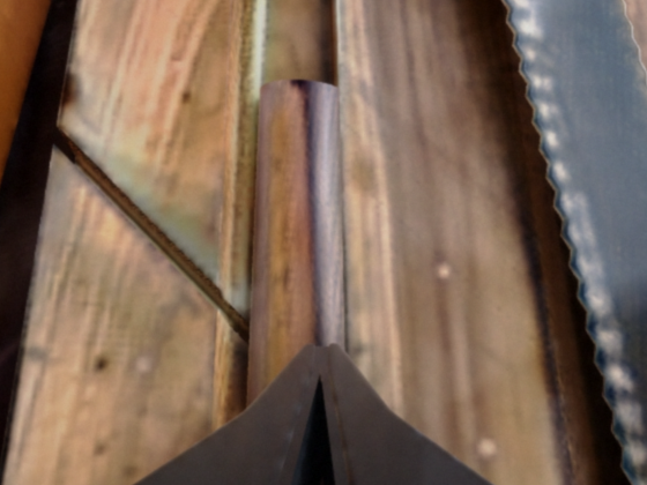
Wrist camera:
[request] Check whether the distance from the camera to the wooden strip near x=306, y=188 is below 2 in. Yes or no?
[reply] No.
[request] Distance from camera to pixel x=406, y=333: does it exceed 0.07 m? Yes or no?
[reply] Yes.
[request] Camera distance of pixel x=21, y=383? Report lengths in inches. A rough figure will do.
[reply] 4
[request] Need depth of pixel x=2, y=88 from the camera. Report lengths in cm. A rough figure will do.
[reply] 17
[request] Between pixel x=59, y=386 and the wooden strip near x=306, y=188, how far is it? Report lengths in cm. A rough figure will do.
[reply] 5
